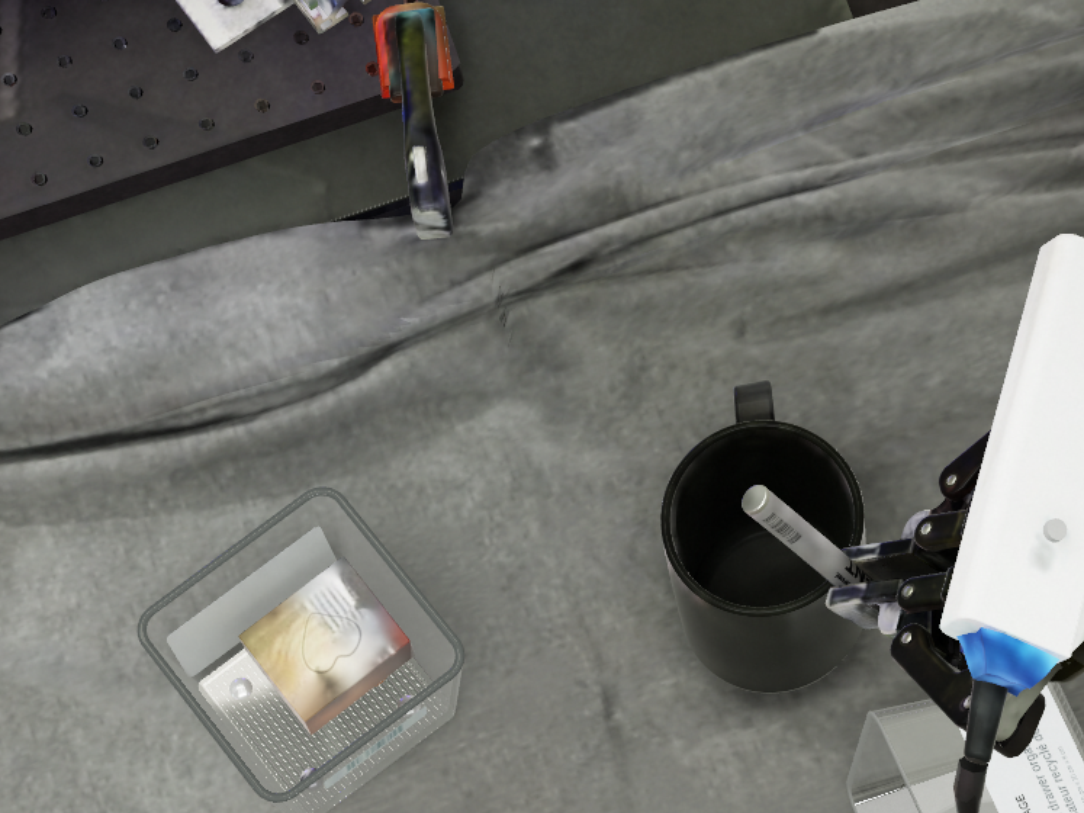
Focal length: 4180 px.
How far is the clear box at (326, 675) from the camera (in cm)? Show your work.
True span ≈ 11.2 cm
Opposite edges: (228, 548), (393, 762)
Span in pixels = √((393 - 228)² + (762 - 548)²) = 270 px
Distance from the camera = focal length × true span / span in pixels = 4180 × 11.2 / 270 = 173.4 cm
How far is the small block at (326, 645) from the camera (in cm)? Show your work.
True span ≈ 5.6 cm
Opposite edges: (274, 686), (381, 604)
Span in pixels = √((381 - 274)² + (686 - 604)²) = 135 px
Distance from the camera = focal length × true span / span in pixels = 4180 × 5.6 / 135 = 173.4 cm
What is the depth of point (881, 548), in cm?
144.0
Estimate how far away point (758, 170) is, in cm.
180.1
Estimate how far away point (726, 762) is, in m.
1.72
